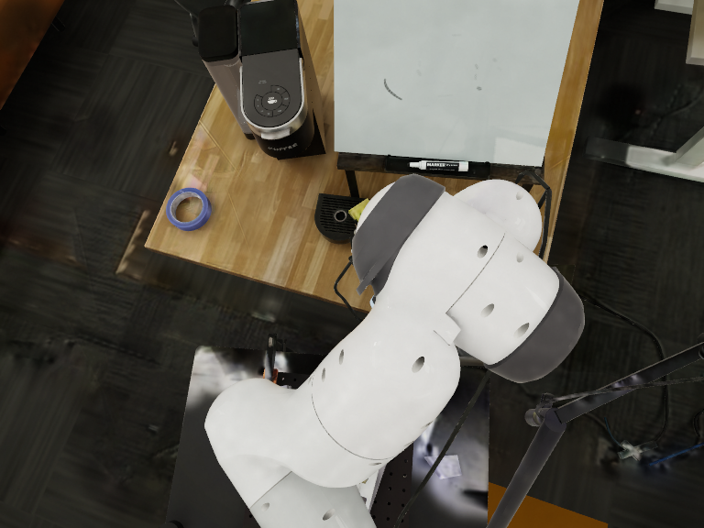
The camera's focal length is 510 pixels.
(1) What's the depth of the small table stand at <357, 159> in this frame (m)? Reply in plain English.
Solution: Roughly 1.008m from the viewpoint.
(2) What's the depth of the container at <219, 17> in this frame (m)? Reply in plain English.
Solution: Roughly 1.002m from the viewpoint.
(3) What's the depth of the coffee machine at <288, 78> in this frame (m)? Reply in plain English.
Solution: Roughly 0.945m from the viewpoint.
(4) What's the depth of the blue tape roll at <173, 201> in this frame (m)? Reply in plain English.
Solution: Roughly 1.215m from the viewpoint.
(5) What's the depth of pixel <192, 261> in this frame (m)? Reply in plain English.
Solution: Roughly 1.207m from the viewpoint.
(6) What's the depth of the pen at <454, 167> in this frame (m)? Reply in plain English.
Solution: Roughly 0.962m from the viewpoint.
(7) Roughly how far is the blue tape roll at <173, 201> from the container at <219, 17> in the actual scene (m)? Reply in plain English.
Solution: Roughly 0.431m.
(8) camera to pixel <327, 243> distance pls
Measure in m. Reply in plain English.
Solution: About 1.173m from the camera.
